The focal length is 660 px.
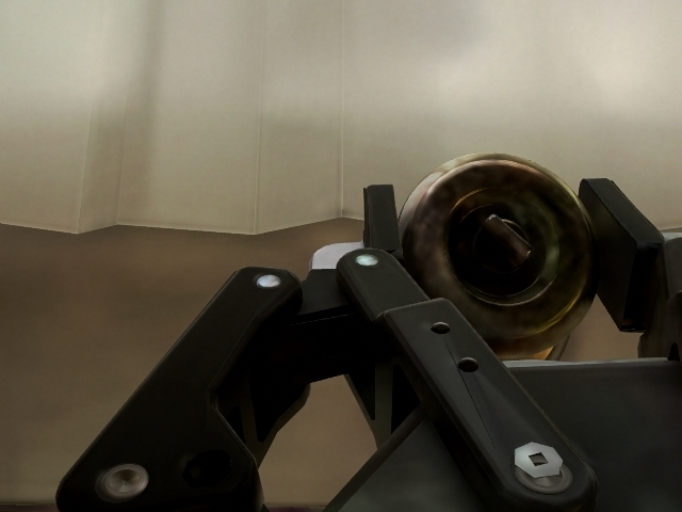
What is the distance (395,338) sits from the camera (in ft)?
0.32

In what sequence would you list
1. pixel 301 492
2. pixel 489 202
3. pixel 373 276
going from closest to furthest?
pixel 373 276 → pixel 489 202 → pixel 301 492

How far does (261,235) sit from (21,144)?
3.01 inches

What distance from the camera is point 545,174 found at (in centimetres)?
15.2

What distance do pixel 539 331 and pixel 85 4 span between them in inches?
7.02

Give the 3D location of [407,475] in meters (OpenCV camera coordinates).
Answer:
(0.008, 0.027, 0.081)

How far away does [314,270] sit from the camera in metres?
0.13

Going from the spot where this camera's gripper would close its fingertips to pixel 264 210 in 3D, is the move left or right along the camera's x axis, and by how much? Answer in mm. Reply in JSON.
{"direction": "left", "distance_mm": 59}

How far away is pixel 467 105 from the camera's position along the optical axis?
0.667 ft

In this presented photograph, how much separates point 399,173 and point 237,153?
0.05m

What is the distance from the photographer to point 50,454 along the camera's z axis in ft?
0.64

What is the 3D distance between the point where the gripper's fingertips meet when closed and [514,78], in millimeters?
53

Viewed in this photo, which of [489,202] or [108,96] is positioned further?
[108,96]

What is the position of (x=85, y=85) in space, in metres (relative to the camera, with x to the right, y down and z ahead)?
(-0.082, -0.055, 0.212)

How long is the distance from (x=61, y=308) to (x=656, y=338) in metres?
0.17

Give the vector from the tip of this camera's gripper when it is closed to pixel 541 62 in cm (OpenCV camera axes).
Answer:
(2.5, -4.7, 3.0)

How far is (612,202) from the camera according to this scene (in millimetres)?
147

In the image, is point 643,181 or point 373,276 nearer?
point 373,276

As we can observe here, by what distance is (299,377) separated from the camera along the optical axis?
0.406ft

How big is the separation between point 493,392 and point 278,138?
5.41 inches

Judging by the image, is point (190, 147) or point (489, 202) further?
point (190, 147)

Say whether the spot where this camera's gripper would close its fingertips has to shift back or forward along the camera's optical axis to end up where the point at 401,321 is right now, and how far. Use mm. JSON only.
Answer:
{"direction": "back", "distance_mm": 72}

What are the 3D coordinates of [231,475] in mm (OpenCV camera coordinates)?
(-13, 26, 79)

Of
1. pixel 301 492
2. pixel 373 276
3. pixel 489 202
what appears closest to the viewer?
pixel 373 276

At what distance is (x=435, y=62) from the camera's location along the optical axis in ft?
0.70

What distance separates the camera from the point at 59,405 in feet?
0.65

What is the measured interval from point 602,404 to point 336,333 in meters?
0.05
